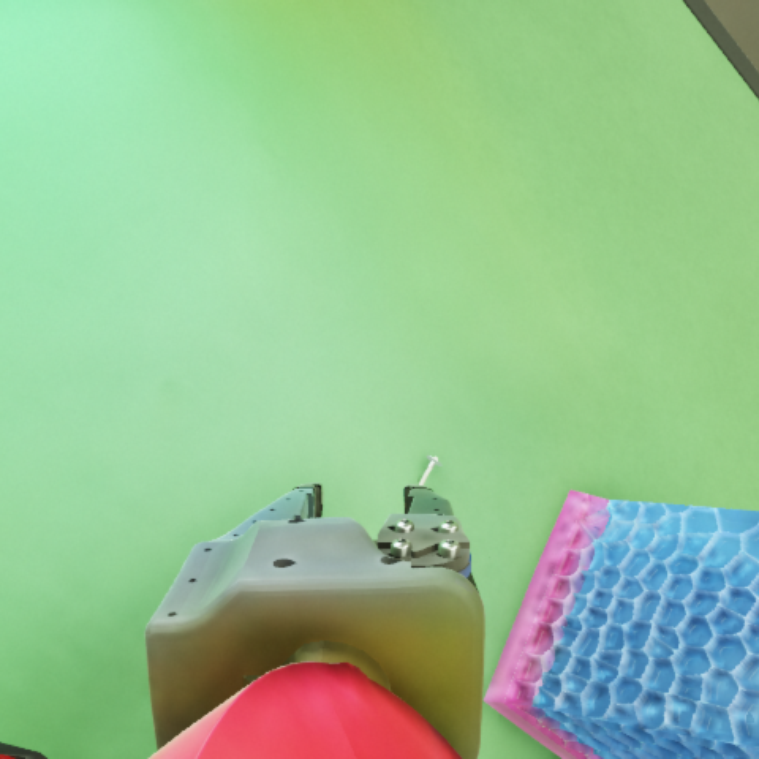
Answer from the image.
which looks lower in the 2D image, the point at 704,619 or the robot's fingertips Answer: The point at 704,619
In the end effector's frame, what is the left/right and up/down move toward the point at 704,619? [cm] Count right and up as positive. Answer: 14, -6
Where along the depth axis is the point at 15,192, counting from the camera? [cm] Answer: 24
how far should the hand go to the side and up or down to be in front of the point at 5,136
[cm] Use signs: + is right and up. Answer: -15, 13
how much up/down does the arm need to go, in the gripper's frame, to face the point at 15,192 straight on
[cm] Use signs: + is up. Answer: 11
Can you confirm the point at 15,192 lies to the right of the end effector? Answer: Nope
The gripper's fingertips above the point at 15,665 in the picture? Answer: Yep
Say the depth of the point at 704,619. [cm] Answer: 24
